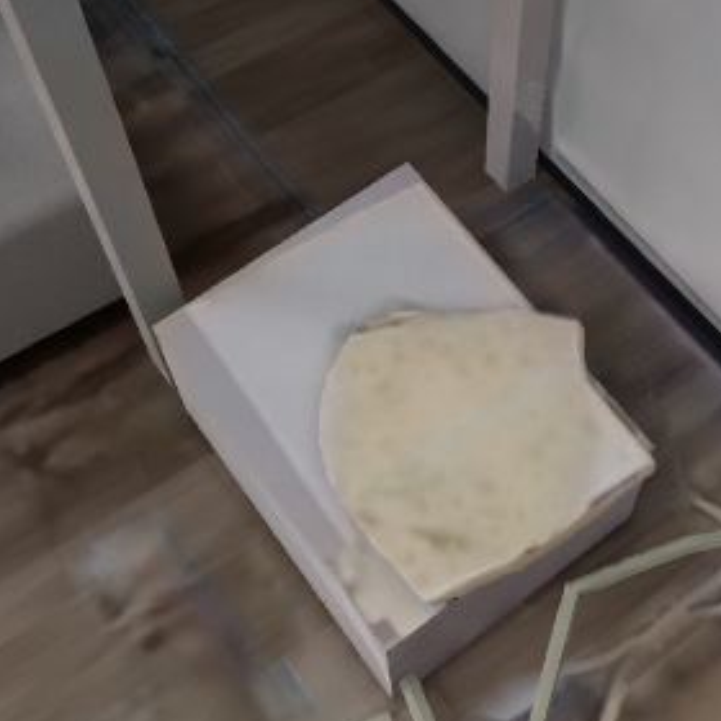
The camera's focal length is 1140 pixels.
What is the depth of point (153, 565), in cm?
128.3
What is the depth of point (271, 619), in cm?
126.2
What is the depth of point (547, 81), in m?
1.469
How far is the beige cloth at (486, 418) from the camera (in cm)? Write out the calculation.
True size ≈ 28.3 cm
Opposite edges: (339, 496), (586, 366)
Size in the image = √((586 − 339)² + (496 − 366)²) = 279 px
Distance = focal length × true size / size in the image = 1140 × 28.3 / 279 = 115.6 cm
